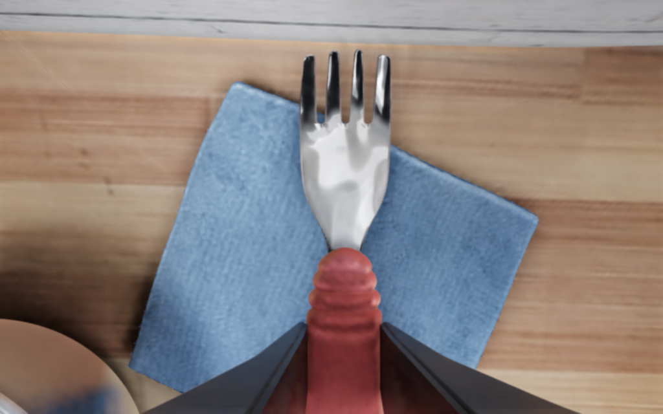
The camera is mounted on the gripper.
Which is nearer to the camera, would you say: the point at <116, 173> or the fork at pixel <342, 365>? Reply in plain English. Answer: It looks like the fork at pixel <342, 365> is nearer.
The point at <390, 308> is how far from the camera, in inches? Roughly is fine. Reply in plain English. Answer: The depth is 5 inches.
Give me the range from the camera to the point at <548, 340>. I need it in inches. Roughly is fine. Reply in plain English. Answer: 5 inches or so.
